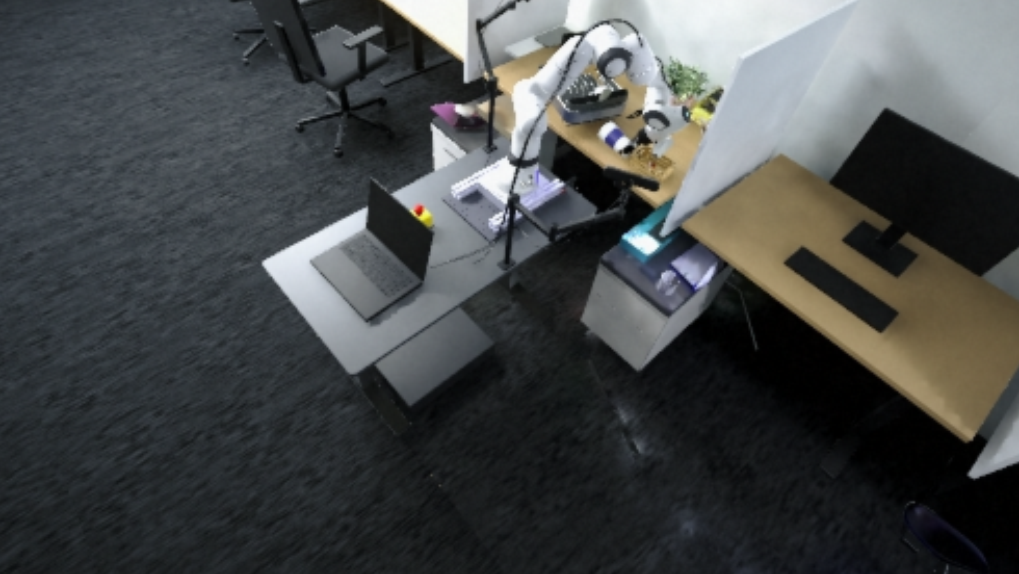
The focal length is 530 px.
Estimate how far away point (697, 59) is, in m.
2.608
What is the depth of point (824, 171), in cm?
240.1
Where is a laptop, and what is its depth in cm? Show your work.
Pixel: (364, 283)
Endpoints: (340, 294), (413, 212)
Span in pixels = sqrt((413 - 340)^2 + (294 - 212)^2) = 110 px
Real span: about 39.3 cm
Distance = focal length * real span / span in pixels = 530 * 39.3 / 110 = 189.4 cm
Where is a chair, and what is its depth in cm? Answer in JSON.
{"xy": [277, 15], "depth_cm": 268.7}
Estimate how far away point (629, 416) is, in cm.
243.6
